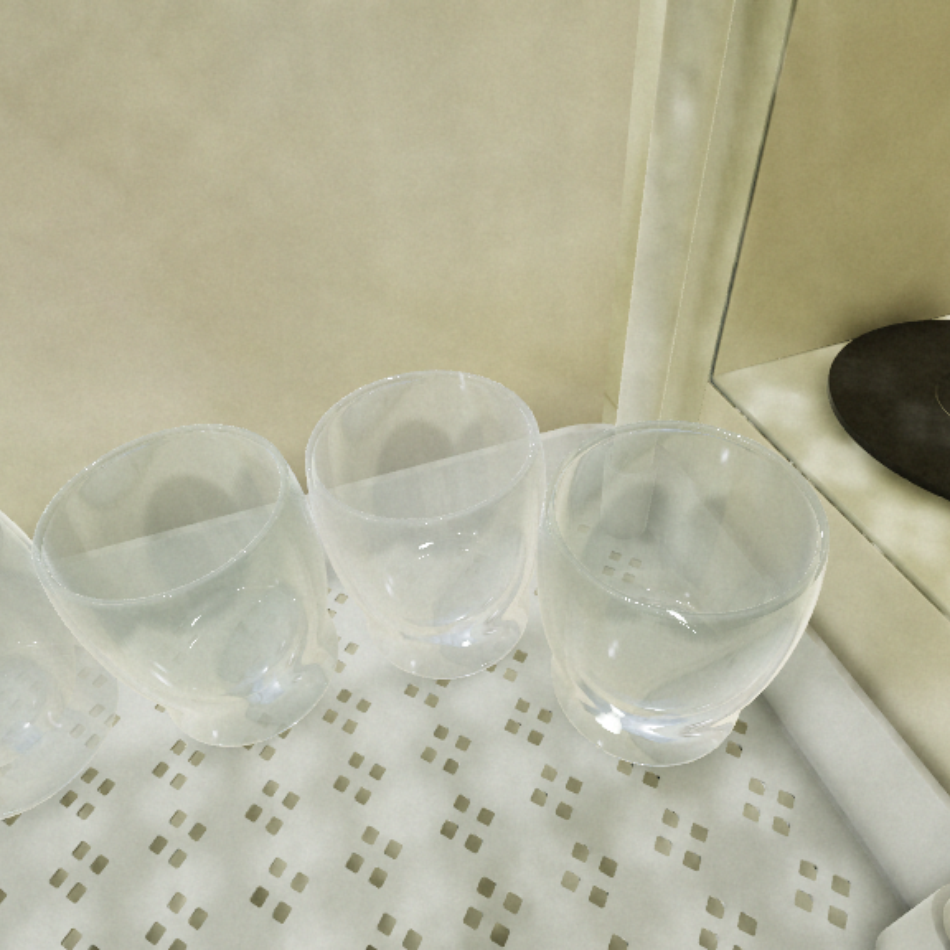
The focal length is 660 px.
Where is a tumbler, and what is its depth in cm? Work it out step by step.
Location: (122, 551)
Edges: (125, 443), (272, 737)
Apparent size = √((272 - 125)² + (737 - 443)²) = 329 px
Physical size ≈ 10.1 cm
Depth = focal length × physical size / apparent size = 660 × 10.1 / 329 = 20.3 cm
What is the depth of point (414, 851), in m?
0.189
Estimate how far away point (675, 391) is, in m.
0.235
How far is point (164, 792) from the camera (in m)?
0.206
